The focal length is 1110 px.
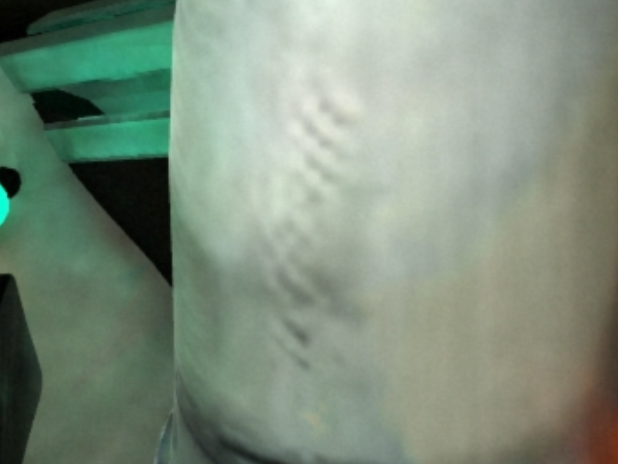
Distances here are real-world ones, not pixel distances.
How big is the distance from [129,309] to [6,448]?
89 mm

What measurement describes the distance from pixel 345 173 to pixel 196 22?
0.023m

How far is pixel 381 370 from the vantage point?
0.123 meters

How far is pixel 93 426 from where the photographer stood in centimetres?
20.8

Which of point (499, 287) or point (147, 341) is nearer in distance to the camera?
point (499, 287)

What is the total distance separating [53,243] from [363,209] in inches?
4.60

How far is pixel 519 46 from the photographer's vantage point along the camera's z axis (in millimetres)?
107

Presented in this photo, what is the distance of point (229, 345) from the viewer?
0.130 meters

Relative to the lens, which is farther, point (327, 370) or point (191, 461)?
point (191, 461)

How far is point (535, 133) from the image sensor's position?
113mm

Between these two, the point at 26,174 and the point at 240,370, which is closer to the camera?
the point at 240,370

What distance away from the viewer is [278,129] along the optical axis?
11.2cm

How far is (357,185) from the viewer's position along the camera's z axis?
4.41 inches

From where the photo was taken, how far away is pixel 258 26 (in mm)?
108

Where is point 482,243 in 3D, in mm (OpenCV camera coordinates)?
(18, 1, 117)

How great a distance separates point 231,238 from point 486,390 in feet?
0.112

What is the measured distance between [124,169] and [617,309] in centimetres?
10.4

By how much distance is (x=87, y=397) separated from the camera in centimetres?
20.9

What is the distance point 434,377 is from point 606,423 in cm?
3.5

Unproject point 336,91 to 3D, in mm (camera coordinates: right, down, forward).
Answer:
(3, -14, 108)

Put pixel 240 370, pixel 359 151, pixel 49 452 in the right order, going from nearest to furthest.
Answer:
pixel 359 151, pixel 240 370, pixel 49 452

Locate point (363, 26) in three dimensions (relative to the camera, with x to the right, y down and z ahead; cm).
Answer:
(0.5, -1.9, 10.4)

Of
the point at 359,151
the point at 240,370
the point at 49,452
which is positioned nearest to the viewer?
the point at 359,151
